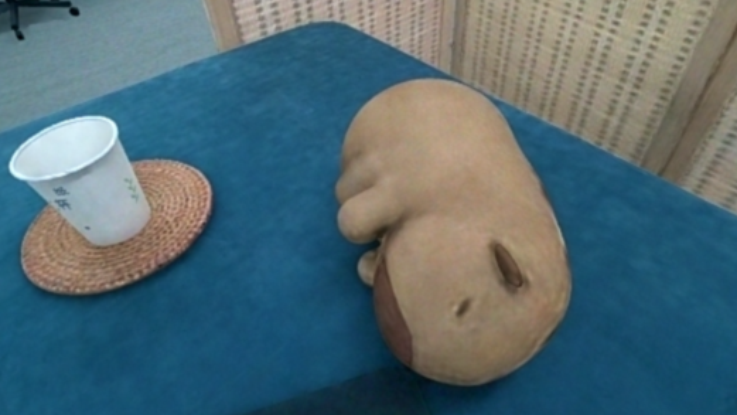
[request] What's the range from the camera to the brown rattan coaster @ <103, 268>?
[reply] Maybe 354 mm.
[request] Could you figure out which of the surface at <529, 245> and the white paper cup @ <71, 153> is farther away?
[reply] It would be the white paper cup @ <71, 153>.
[request] How much more distant than the brown capybara plush @ <497, 288> is the surface at <154, 173>?
[reply] The surface at <154, 173> is farther by 216 mm.
[request] Now find how far the brown rattan coaster @ <103, 268> is from the surface at <651, 393>.
[reply] My estimate is 391 mm.
